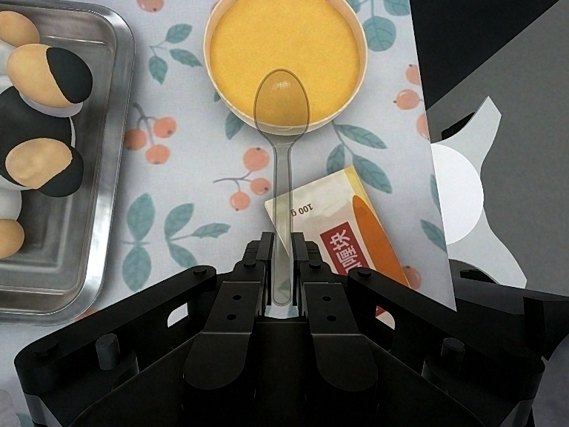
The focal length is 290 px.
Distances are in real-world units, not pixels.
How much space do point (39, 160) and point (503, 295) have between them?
18.18 inches

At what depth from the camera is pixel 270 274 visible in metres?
0.12

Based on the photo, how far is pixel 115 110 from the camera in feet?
0.76

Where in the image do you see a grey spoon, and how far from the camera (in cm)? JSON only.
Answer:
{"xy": [279, 110], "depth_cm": 17.2}

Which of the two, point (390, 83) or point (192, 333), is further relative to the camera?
point (390, 83)

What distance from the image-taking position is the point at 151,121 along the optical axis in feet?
0.83

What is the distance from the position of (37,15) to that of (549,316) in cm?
48.3

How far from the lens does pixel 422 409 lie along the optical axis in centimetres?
5.9

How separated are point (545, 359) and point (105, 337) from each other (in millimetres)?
315

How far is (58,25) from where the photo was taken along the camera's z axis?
0.24 meters

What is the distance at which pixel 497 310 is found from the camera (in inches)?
10.79

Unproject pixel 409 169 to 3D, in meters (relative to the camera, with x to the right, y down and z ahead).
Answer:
(0.111, -0.039, 0.260)

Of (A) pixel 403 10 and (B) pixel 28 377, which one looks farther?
(A) pixel 403 10

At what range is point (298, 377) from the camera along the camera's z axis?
0.216 ft

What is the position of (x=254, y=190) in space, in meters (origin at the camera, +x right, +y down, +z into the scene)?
(-0.026, -0.020, 0.252)

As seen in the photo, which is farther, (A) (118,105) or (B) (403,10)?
(B) (403,10)

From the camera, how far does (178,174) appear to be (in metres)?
0.25

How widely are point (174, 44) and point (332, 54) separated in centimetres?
14.3
